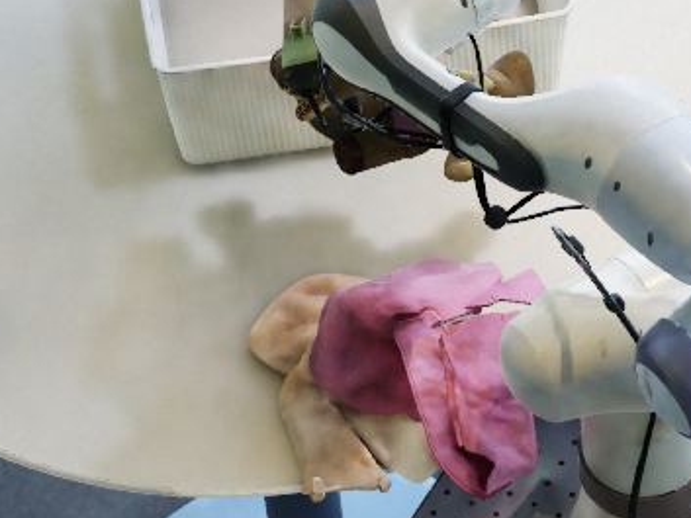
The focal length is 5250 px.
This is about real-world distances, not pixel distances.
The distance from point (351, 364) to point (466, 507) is 0.27 metres.
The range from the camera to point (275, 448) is 4.58 metres.
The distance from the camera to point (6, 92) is 4.82 metres.
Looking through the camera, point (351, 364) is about 4.54 metres away.
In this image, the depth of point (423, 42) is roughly 4.19 metres.
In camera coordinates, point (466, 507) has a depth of 4.76 metres.
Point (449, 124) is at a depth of 4.14 metres.
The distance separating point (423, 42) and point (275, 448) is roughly 0.53 metres.
